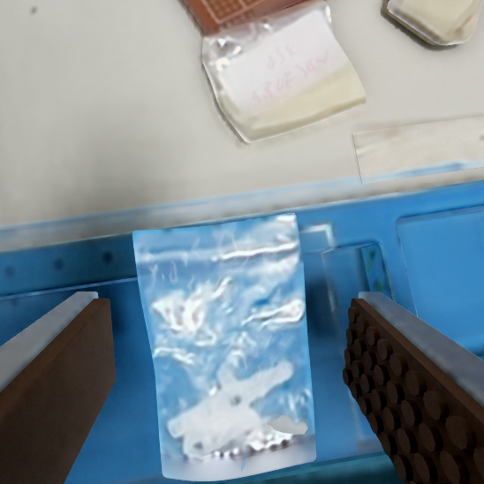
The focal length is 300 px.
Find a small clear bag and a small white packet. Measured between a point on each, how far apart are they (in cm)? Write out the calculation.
Small clear bag: pixel (240, 401), depth ≈ 7.4 cm
Small white packet: pixel (268, 61), depth ≈ 8.7 cm
Difference across the image ≈ 9.3 cm
Depth difference = 8.7 − 7.4 = 1.3 cm
Total distance = √(difference across the image² + depth difference²) = √(9.3² + 1.3²) = 9.4 cm
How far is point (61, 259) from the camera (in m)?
0.073
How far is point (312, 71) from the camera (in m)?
0.088
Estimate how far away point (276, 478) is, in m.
0.074
